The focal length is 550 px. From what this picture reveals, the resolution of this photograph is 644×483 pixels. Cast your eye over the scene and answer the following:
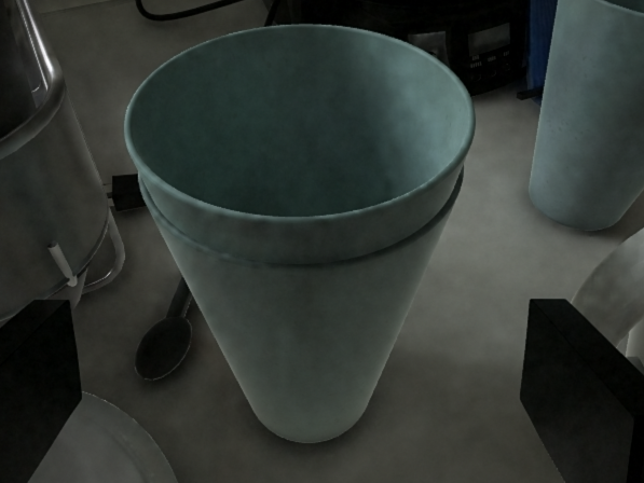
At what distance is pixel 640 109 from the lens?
0.237 m

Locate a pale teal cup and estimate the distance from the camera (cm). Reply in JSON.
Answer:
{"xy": [326, 349], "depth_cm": 15.3}

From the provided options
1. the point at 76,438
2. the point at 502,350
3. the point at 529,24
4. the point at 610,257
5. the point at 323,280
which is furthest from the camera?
the point at 529,24

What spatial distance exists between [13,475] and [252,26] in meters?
0.464

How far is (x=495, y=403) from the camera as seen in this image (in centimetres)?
23.9

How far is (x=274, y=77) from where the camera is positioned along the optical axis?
177mm

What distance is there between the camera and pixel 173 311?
0.845ft

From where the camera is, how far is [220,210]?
11.1 cm

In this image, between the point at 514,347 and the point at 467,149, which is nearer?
the point at 467,149

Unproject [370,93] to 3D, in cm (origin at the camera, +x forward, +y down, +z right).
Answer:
(17.5, -4.8, 1.6)

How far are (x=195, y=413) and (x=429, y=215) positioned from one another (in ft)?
0.509

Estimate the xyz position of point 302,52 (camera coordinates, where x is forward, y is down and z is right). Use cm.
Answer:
(17.3, -6.0, -0.6)

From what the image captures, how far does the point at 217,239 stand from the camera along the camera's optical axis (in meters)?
0.120

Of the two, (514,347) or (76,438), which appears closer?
(76,438)

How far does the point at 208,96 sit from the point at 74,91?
11.60 inches

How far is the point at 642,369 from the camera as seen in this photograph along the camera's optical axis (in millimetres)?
200

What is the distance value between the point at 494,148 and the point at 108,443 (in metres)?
0.288

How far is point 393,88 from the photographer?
0.169 meters
